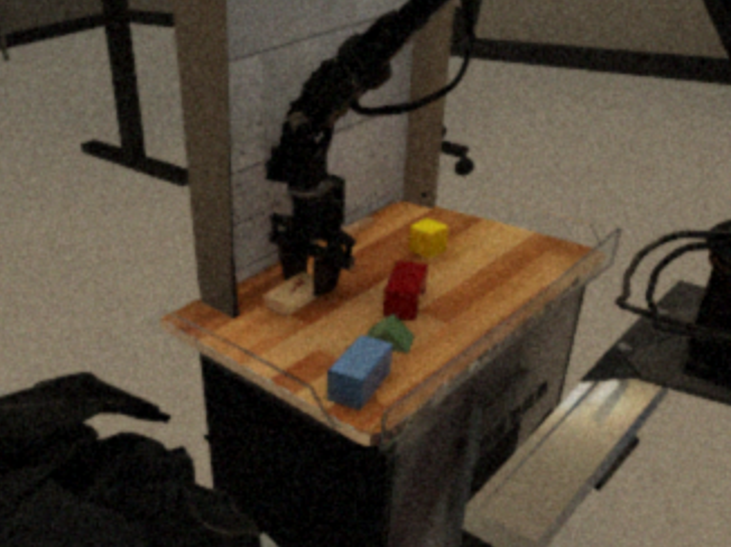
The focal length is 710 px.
Along the viewing direction, how far away is the blue block near (366, 375)? (Unit: inches) Reply in plain English.
The photo places the blue block near (366, 375) at a depth of 22.3 inches.
What distance is the point at (480, 283) from the camera at? (Unit: inches) Reply in plain English.
The camera is separated from the point at (480, 283) by 30.0 inches.
how far between the point at (687, 344) and the blue block near (366, 375)
(Unit: inches) Reply in plain English.
The 3D distance between the point at (687, 344) and the blue block near (366, 375) comes to 8.7 inches.
